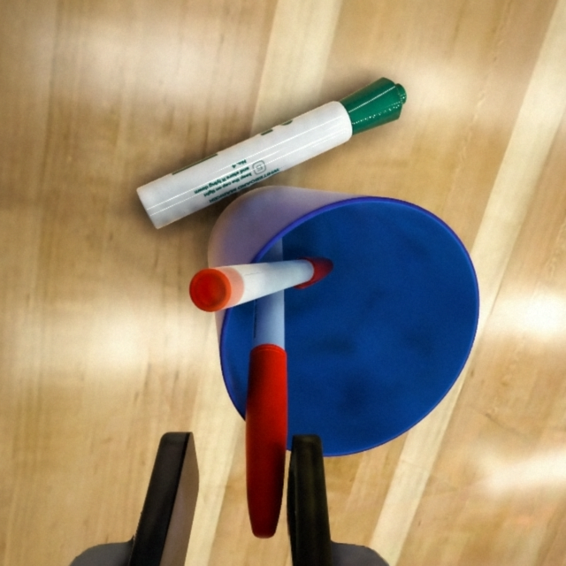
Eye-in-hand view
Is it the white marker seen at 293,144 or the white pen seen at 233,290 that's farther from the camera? The white marker
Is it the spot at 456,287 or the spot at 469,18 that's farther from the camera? The spot at 469,18
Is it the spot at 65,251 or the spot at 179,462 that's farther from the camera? The spot at 65,251
